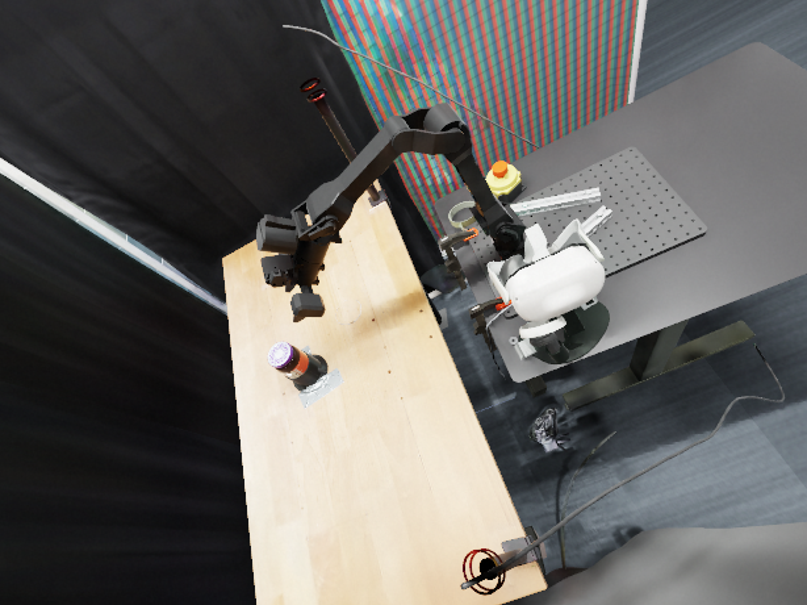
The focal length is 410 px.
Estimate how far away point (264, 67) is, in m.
1.109
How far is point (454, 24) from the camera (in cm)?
126.4
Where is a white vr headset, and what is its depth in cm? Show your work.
Location: (560, 288)
Edge pixels: (504, 301), (592, 242)
Size in the image = √((592 - 504)² + (301 - 242)²) = 106 px
True size ≈ 19.2 cm
Depth = focal length · true size / size in the image = 410 · 19.2 / 106 = 74.3 cm
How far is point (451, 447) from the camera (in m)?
0.876
